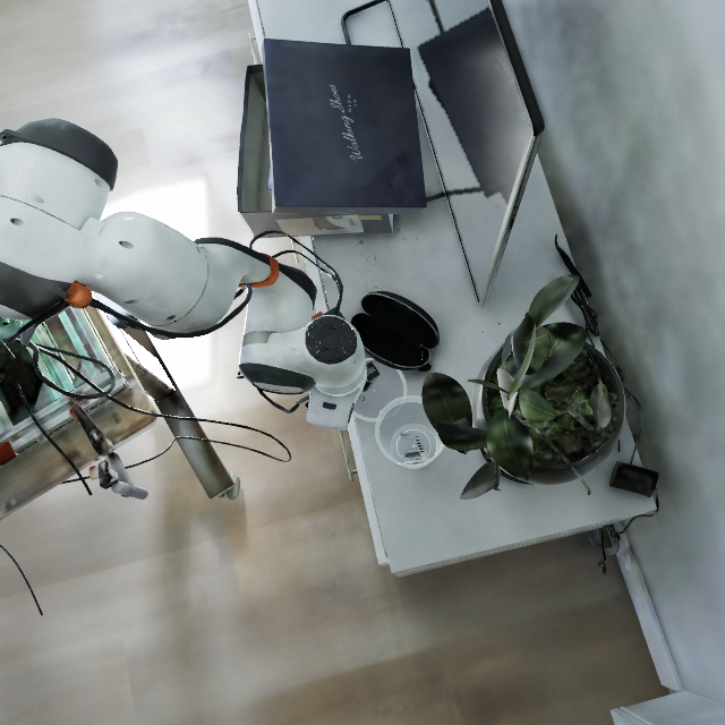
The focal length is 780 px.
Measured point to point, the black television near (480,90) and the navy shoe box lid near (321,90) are 1.4 feet apart.
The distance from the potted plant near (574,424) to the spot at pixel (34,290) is 2.5 feet.
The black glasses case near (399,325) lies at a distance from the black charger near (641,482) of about 1.6 feet.
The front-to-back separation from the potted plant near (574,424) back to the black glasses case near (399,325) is 0.8 feet.
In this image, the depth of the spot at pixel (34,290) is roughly 2.6 feet.
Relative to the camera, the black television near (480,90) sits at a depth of 3.4 feet.
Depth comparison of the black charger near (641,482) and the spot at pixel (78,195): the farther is the black charger near (641,482).
